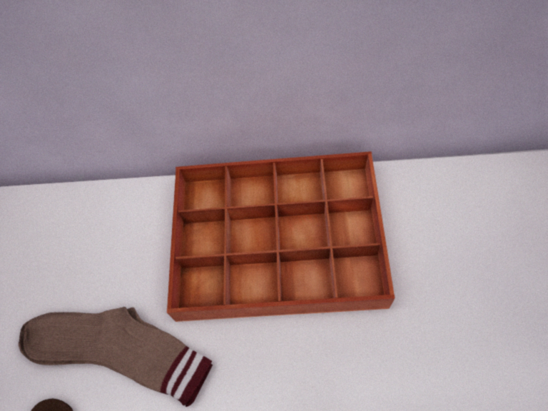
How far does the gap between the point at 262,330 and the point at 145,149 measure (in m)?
0.37

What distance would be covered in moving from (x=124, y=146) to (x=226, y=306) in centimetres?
33.5

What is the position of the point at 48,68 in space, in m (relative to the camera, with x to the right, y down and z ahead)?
(-0.310, -0.189, 0.661)

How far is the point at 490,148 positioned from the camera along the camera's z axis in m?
0.89

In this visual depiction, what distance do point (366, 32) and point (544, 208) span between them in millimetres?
452

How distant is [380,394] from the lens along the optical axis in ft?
2.30

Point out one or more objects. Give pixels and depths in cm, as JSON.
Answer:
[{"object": "grey brown sock", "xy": [38, 342], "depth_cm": 75.6}, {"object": "brown wooden box", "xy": [319, 210], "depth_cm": 81.6}]

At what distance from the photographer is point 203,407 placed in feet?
2.32

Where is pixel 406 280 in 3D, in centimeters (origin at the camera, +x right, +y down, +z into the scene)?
(21.4, 12.1, 77.6)

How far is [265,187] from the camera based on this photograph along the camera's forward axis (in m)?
0.86

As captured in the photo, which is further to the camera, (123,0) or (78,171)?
(78,171)

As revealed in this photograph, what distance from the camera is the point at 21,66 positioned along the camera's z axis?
65.5cm

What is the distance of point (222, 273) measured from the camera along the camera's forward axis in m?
0.79

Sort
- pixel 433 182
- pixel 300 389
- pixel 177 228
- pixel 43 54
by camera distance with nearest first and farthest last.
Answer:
pixel 43 54
pixel 300 389
pixel 177 228
pixel 433 182

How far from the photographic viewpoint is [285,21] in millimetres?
607

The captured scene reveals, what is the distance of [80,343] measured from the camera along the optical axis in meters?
0.76

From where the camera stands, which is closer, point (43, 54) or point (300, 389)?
point (43, 54)

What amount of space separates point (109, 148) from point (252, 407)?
487mm
